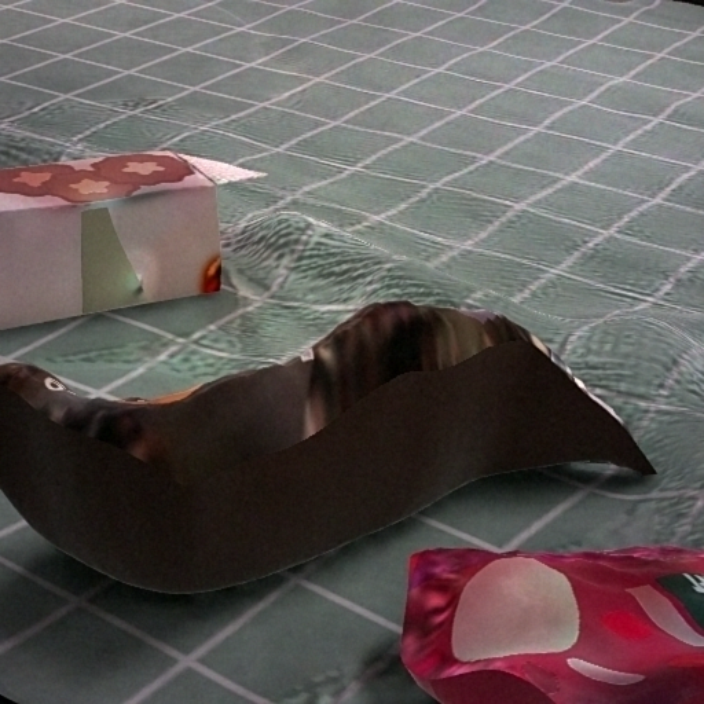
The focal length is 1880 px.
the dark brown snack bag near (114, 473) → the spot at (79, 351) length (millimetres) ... 162
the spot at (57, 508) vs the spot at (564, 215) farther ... spot at (564, 215)
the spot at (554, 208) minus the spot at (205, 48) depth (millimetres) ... -181
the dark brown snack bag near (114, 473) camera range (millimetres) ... 464
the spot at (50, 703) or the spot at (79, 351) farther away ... spot at (79, 351)
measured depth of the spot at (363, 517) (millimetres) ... 514
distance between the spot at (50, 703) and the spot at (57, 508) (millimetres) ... 60
